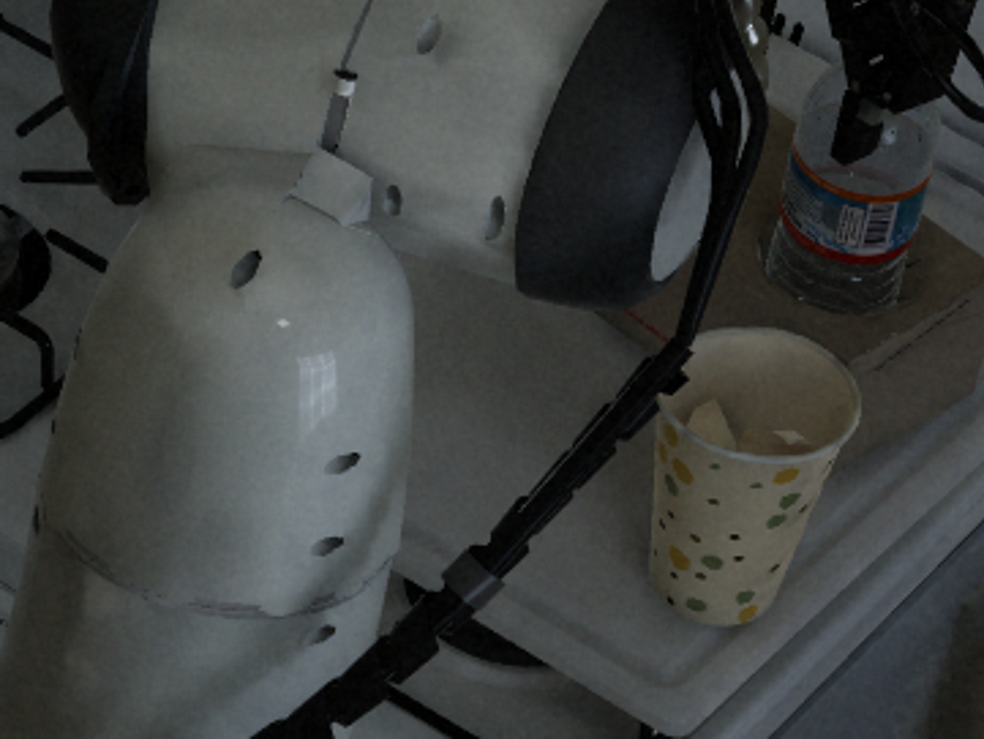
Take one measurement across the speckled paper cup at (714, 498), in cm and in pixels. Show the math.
Real size ≈ 13.2 cm
Opposite edges: (665, 603), (794, 332)
Size in the image = √((794 - 665)² + (603 - 332)²) = 300 px
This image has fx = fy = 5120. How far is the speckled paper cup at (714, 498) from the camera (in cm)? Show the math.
Distance from the camera = focal length · real size / size in the image = 5120 · 13.2 / 300 = 225.3 cm
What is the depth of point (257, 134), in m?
1.527
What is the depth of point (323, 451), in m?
1.500
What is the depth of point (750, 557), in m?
2.204
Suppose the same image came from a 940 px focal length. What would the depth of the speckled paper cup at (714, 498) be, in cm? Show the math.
Distance from the camera = focal length · real size / size in the image = 940 · 13.2 / 300 = 41.4 cm
